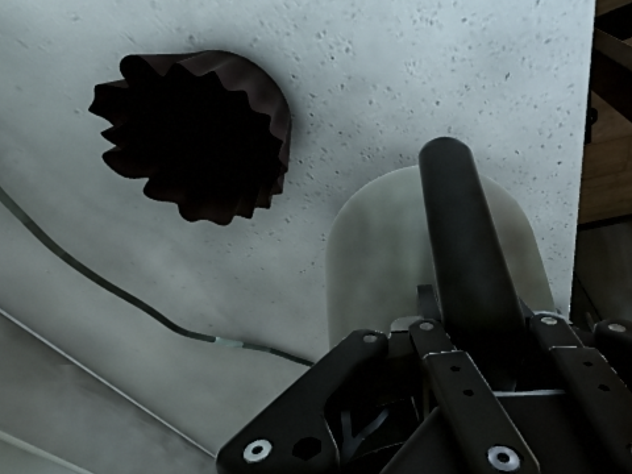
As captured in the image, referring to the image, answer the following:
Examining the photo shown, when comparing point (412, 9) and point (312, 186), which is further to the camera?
point (312, 186)

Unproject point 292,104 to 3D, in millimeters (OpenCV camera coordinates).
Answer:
(-12, -98, 287)

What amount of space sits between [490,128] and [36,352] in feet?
1.904

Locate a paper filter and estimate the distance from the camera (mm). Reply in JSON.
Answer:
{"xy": [161, 103], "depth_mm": 295}

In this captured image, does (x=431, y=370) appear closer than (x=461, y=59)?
Yes

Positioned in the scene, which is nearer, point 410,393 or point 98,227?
point 410,393

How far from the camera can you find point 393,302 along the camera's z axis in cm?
17.3

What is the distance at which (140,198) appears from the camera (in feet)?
1.198

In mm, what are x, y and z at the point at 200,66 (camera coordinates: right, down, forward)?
(-62, -98, 233)

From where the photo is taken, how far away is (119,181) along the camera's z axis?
357mm

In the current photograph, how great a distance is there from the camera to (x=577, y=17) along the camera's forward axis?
0.216 meters

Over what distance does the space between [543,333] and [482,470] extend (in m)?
0.059

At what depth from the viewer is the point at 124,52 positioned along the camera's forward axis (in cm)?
28.6

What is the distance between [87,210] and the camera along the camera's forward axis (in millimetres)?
383

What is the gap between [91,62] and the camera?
295 millimetres

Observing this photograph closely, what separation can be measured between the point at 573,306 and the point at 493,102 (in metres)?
1.050

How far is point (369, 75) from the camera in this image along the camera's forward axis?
0.263 metres

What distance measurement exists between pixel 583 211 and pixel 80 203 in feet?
5.107
